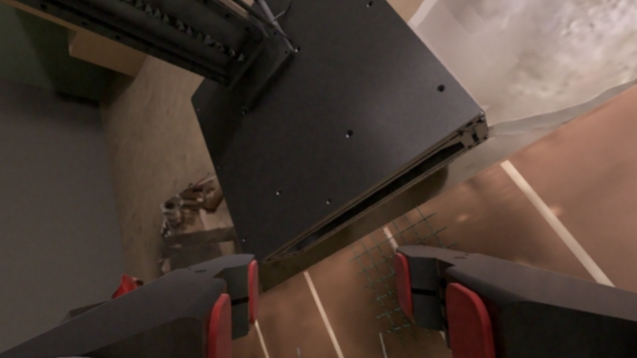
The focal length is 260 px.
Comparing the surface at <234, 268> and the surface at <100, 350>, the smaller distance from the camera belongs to the surface at <100, 350>.
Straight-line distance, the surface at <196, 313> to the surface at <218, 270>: 2.1 inches.
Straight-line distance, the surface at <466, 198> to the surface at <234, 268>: 6.2 inches.
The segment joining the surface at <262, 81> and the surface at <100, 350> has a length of 22.0 inches.
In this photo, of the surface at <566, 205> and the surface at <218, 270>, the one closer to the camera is the surface at <218, 270>.
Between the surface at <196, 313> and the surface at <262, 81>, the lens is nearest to the surface at <196, 313>.
